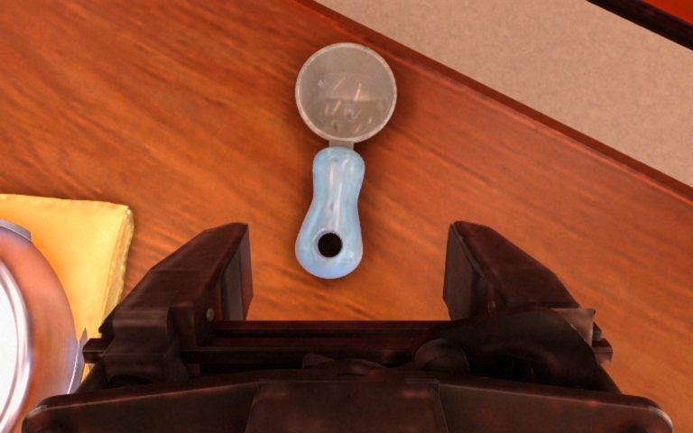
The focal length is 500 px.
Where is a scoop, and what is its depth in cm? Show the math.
Location: (358, 106)
Opposite edges: (346, 42), (346, 275)
Size in the image = 275 - 42 = 233 px
Actual size ~ 8.4 cm
Distance from the camera = focal length * actual size / size in the image = 500 * 8.4 / 233 = 18.0 cm
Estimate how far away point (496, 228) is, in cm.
18.9
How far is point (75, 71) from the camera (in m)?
0.202
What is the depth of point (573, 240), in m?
0.188
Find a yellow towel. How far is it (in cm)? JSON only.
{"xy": [95, 230], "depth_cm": 18.4}
